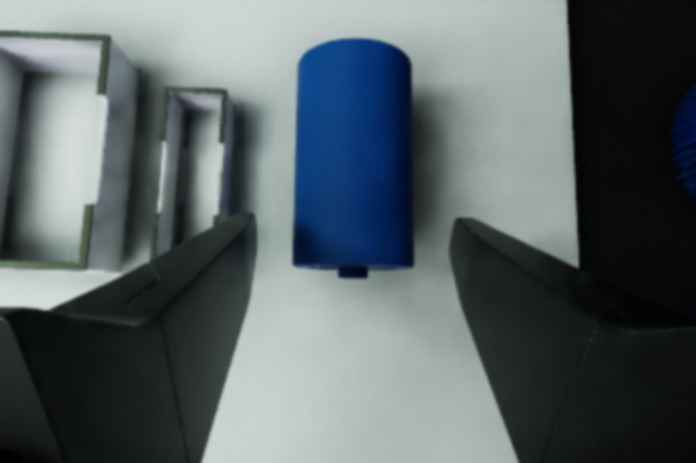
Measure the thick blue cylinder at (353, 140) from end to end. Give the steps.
Physical size: about 6.2 cm
Edge pixels: (353, 37), (353, 279)
Size in pixels = 279 - 37 = 242 px
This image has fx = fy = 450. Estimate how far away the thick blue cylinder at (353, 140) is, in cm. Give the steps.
Distance = focal length * physical size / size in pixels = 450 * 6.2 / 242 = 11.5 cm
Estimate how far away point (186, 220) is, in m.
0.138
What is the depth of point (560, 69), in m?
0.149
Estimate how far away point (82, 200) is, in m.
0.138
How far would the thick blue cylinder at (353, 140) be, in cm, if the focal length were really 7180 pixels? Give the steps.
Distance = focal length * physical size / size in pixels = 7180 * 6.2 / 242 = 184.0 cm
